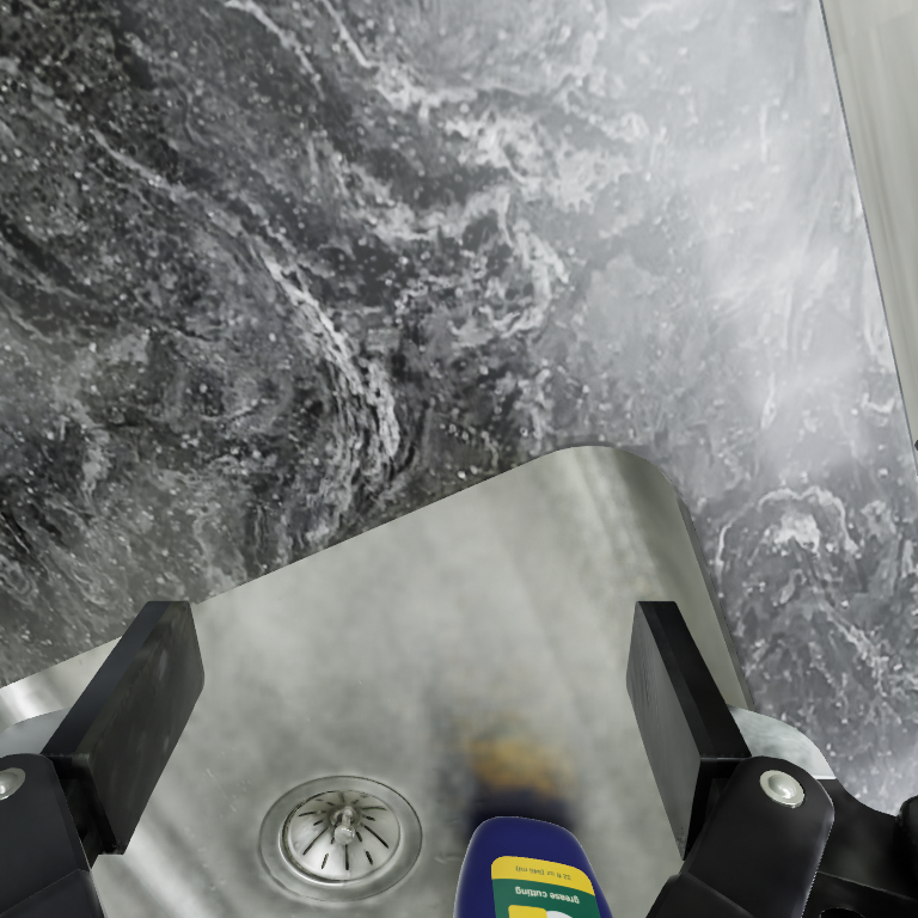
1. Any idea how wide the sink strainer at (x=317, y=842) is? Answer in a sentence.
Width-wise, the sink strainer at (x=317, y=842) comes in at 83 millimeters.
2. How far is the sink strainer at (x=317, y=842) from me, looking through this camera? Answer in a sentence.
From where the picture was taken, the sink strainer at (x=317, y=842) is about 482 millimeters away.
